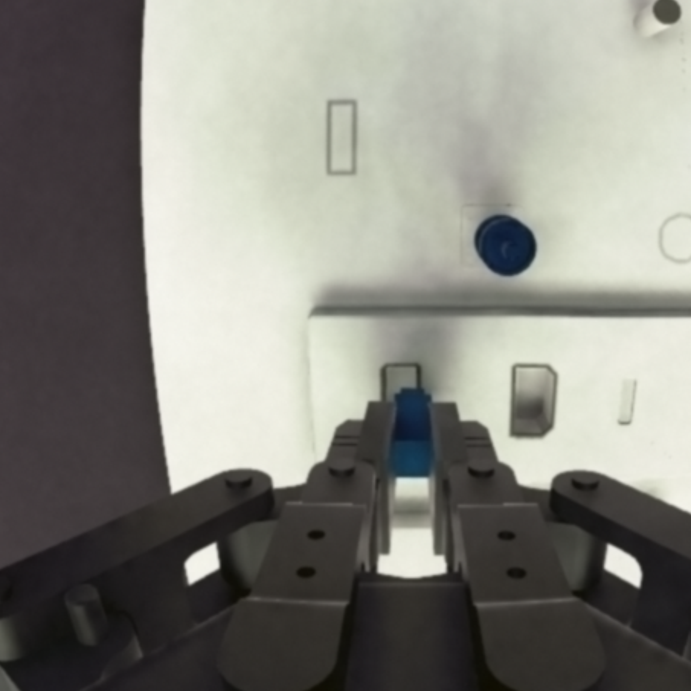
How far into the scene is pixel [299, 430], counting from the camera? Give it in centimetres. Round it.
Roughly 19 centimetres.
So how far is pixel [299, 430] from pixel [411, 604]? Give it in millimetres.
Roughly 115 millimetres.
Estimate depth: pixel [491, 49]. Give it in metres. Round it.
Roughly 0.16 metres.
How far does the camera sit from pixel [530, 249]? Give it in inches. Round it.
Roughly 6 inches.
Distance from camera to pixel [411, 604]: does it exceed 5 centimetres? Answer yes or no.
Yes.
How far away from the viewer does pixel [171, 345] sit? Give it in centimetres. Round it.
Roughly 19 centimetres.
